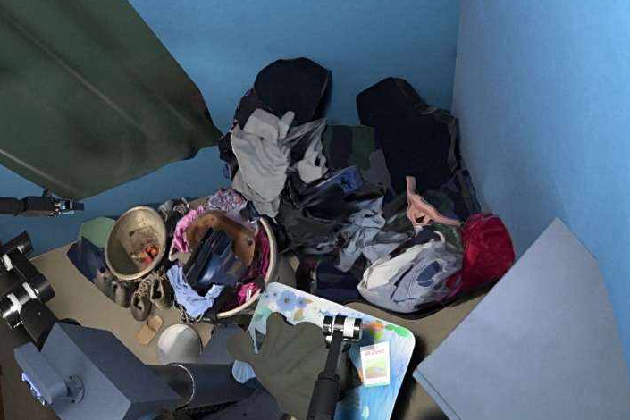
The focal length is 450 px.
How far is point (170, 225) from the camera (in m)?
2.264
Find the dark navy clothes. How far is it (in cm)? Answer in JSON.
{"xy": [273, 81], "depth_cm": 151.3}
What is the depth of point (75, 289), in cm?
242.2
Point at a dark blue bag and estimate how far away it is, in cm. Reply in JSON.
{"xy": [206, 271], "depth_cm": 145.9}
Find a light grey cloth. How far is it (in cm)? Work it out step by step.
Position in the image: (260, 163)
Edge pixels: (238, 164), (290, 162)
Span in the image = sqrt((290 - 238)^2 + (164 - 162)^2) = 52 px
Physical span: about 17.7 cm
Distance from the camera = focal length * physical span / span in the image = 450 * 17.7 / 52 = 153.2 cm
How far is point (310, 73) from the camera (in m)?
1.466
